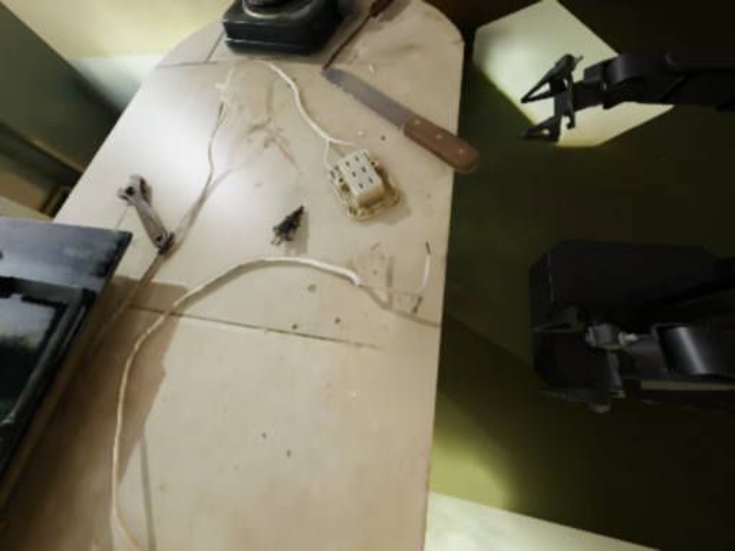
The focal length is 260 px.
The distance separating the spot at (157, 220) and the black gas hob seen at (88, 263) is roughly 99 millimetres.
Along the camera's viewing axis, the knife seen at (427, 137) is 343 millimetres out.
The camera's distance to the cream socket block seen at (371, 181) comes out to 323 millimetres.
A straight line from the cream socket block seen at (371, 181) to the knife seen at (427, 137) would be 100 millimetres long.
